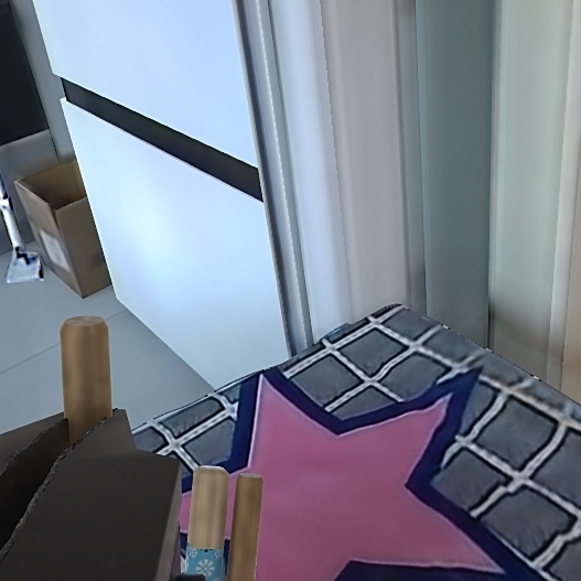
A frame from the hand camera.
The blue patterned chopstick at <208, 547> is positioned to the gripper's right.
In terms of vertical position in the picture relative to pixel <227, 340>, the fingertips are further down.
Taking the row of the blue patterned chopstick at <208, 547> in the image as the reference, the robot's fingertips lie above it.
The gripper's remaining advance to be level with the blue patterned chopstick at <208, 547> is 5cm.
